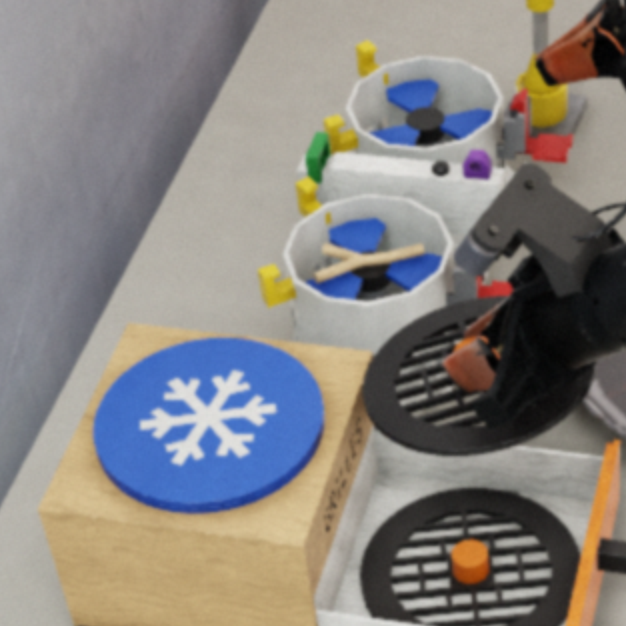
What's the distance between the spot at (613, 359) and the cabinet located at (307, 603) (meters)?
Approx. 0.35 m.

What's the distance between the spot at (75, 193) and the grille located at (539, 521) (meters)?
Approx. 0.54 m.

What's the distance between the spot at (201, 565) and the spot at (465, 451) (meters)?
Approx. 0.19 m.

What's the distance between the spot at (347, 365) and the spot at (441, 101) (meters)?
Approx. 0.38 m.

How far is the grille located at (539, 521) from me, looking through this camera (meters)?
Approx. 1.29 m.

Tell me how far into the scene the spot at (465, 451) sits, measured from the camera. [meters]
Approx. 1.14 m.

i need the depth for the cabinet located at (307, 603)
[meters]
Approx. 1.19 m.

